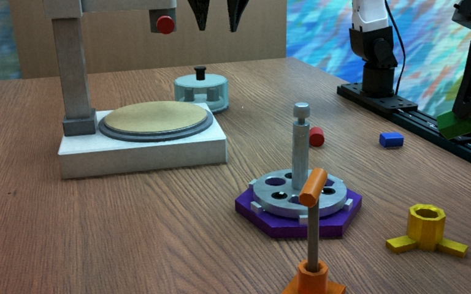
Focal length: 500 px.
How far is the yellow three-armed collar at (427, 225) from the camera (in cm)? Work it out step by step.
Real size ≈ 5.2 cm
Opposite edges: (426, 250), (429, 204)
Size in pixels = sqrt((429 - 426)^2 + (250 - 204)^2) = 46 px
Depth = focal length * real size / size in pixels = 500 * 5.2 / 46 = 56.5 cm
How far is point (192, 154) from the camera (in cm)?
76.7
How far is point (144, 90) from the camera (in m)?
1.221
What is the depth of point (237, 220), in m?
0.618
